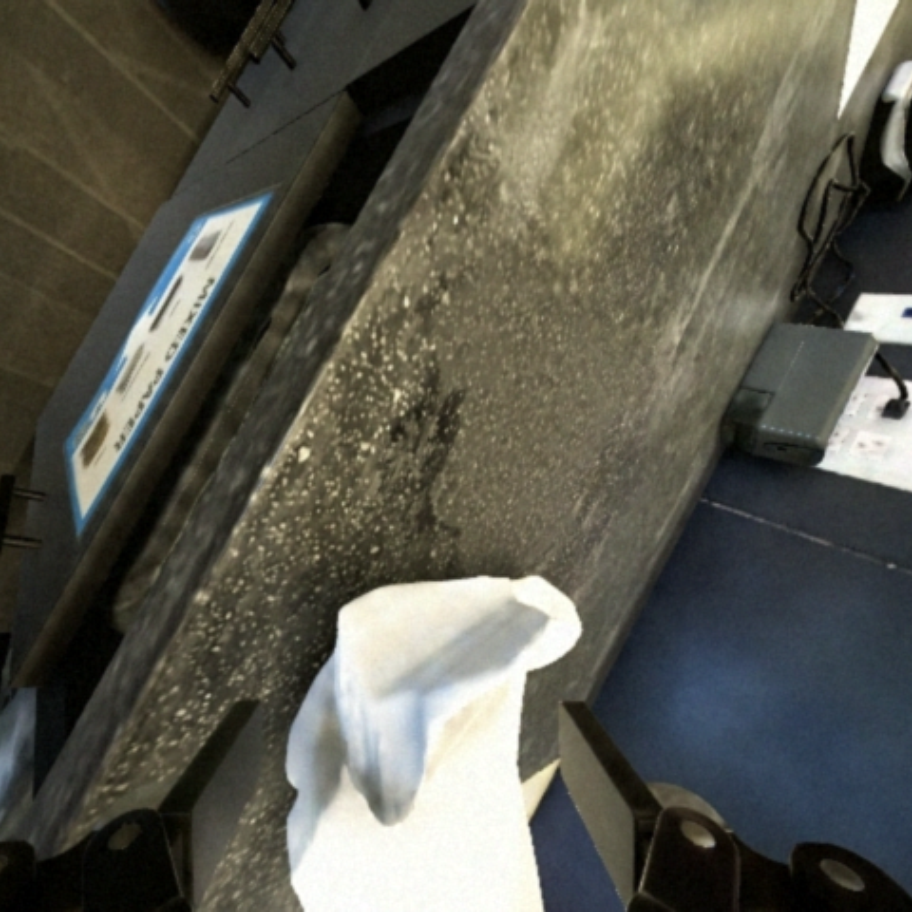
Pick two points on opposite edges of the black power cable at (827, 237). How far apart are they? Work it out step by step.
True size ~ 23.0 cm
Edges: (812, 321), (847, 131)
Apparent size = sqrt((847 - 812)**2 + (321 - 131)**2) = 193 px
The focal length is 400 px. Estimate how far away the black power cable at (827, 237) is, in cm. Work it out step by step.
Depth = focal length * true size / apparent size = 400 * 23.0 / 193 = 47.7 cm
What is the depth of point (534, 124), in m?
0.152
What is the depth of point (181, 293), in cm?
34.5
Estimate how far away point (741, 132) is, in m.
0.270
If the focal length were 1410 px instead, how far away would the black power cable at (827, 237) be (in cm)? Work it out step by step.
Depth = focal length * true size / apparent size = 1410 * 23.0 / 193 = 168.0 cm
